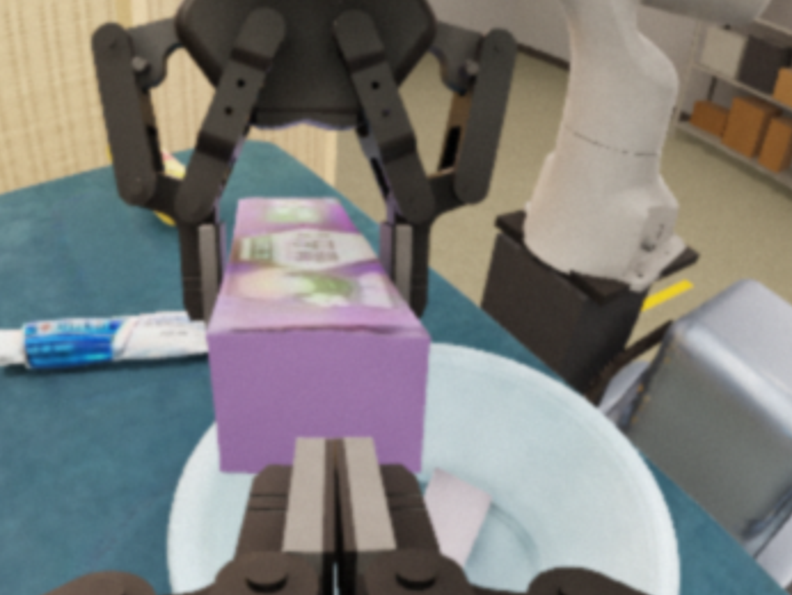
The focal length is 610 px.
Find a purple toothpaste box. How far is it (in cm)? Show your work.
Pixel: (349, 330)
Edge pixels: (206, 336), (429, 336)
Size in pixels = 429 - 206 = 223 px
Actual size ≈ 5.4 cm
Distance from the camera = focal length · actual size / size in pixels = 610 · 5.4 / 223 = 14.8 cm
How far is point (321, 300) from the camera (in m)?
0.17
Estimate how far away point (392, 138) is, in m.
0.18
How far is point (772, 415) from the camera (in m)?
0.44
